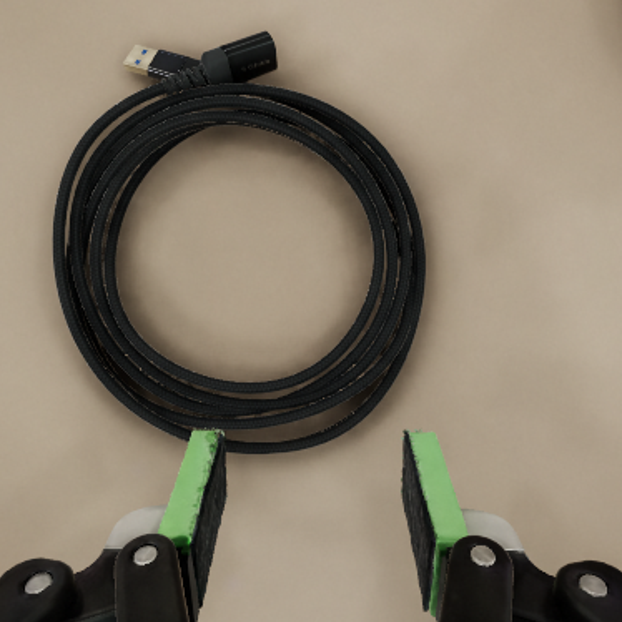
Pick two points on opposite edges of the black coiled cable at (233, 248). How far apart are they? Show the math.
Physical size ≈ 15.1 cm
Opposite edges: (103, 384), (357, 121)
Size in pixels = √((357 - 103)² + (384 - 121)²) = 366 px
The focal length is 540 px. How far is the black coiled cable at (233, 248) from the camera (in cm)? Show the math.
Distance from the camera = focal length × physical size / size in pixels = 540 × 15.1 / 366 = 22.3 cm
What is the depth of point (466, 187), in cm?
23.9
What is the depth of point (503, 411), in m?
0.228
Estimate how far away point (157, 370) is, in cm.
21.9
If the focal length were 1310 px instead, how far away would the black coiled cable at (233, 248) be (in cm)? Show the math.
Distance from the camera = focal length × physical size / size in pixels = 1310 × 15.1 / 366 = 54.0 cm
